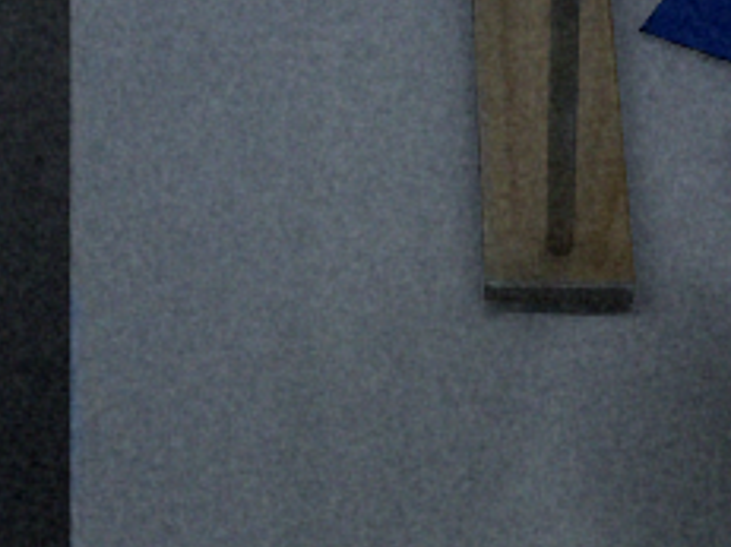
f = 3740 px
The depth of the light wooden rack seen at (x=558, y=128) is 1.94 m.
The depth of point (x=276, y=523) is 1.87 m.
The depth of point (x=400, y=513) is 1.88 m.
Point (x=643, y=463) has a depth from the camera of 1.91 m.
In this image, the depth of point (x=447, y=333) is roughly 1.97 m.
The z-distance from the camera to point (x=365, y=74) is 2.13 m.
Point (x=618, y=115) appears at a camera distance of 2.09 m.
